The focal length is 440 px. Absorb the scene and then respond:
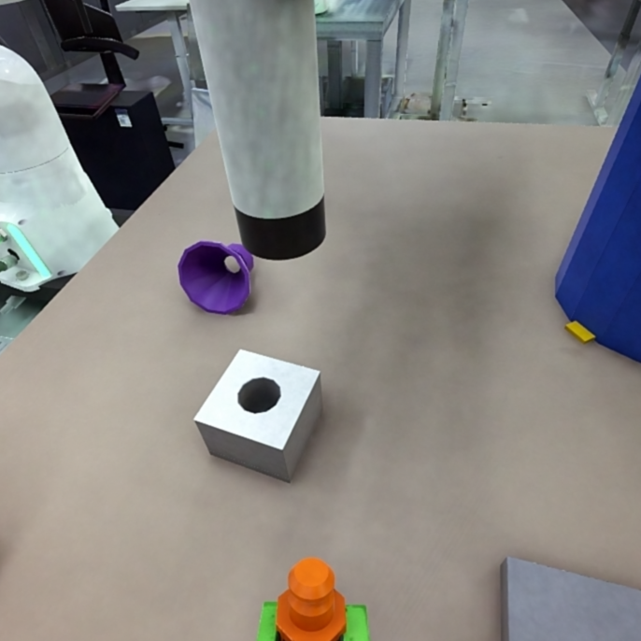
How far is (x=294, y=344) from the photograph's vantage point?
1.087 ft

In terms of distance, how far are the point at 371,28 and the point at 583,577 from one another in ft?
5.868

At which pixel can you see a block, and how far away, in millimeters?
(273, 442), 229 millimeters

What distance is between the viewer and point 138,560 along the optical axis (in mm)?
229

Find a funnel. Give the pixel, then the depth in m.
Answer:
[220, 282], 0.371 m

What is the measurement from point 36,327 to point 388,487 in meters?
0.305

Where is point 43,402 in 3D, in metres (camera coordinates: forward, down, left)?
(0.305, 0.057, 0.194)

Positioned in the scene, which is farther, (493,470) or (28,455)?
(28,455)

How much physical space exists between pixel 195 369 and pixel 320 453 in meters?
0.113

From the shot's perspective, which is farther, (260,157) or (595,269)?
(595,269)

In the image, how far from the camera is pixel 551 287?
1.185ft

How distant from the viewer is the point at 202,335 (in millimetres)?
342

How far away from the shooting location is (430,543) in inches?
9.00

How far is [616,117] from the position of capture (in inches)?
50.36

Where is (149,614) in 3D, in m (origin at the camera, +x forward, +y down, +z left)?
(0.212, 0.143, 0.083)

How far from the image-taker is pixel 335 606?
12.6 cm

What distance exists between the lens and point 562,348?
0.316m

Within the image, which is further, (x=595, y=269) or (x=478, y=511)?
(x=595, y=269)

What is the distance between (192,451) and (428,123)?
20.95 inches
